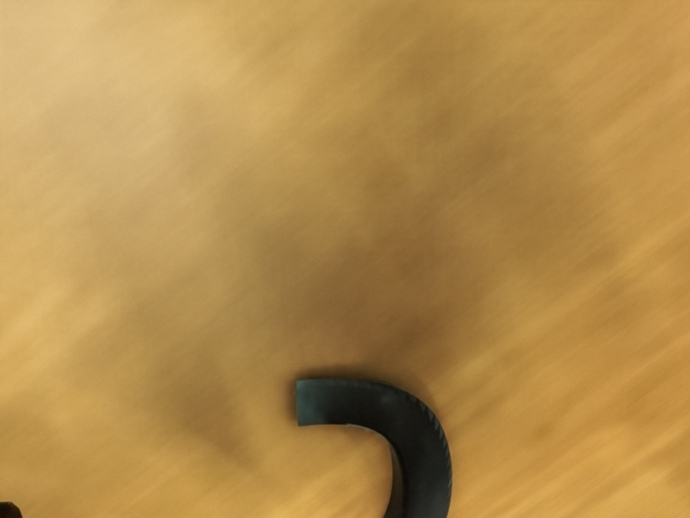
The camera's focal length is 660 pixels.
1. camera to the spot at pixel (115, 21) distance pls
About 5.5 inches
2. What distance is the black curved band seen at (412, 473) from the camera at?
About 7.3 inches
3. From this vantage point, how far off is the spot at pixel (165, 485)?
About 7.2 inches
